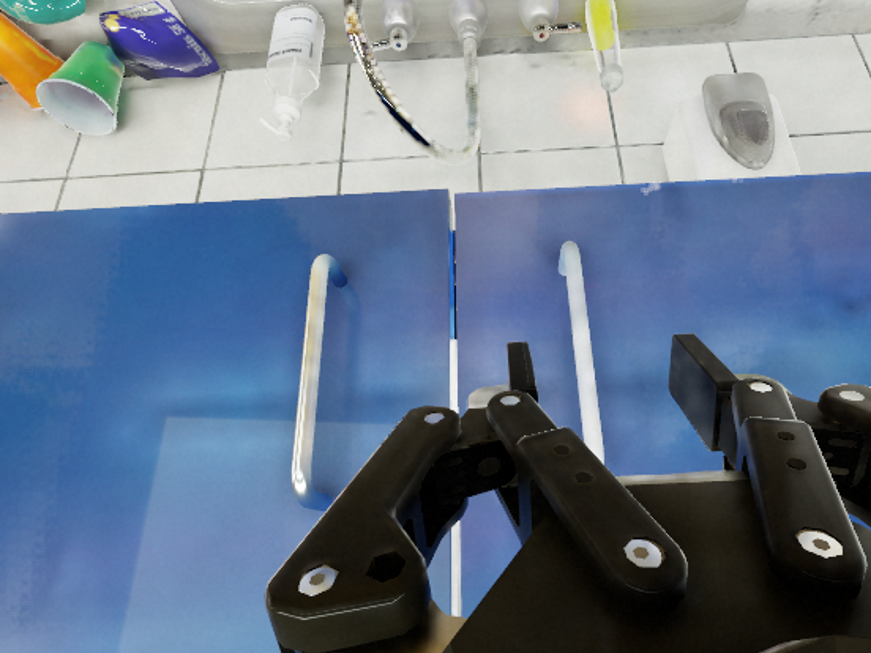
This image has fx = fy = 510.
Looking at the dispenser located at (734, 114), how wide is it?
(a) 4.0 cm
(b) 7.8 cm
b
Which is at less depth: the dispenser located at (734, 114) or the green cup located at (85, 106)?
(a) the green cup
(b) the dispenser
b
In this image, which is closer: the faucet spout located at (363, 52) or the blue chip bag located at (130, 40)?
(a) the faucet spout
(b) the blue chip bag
a
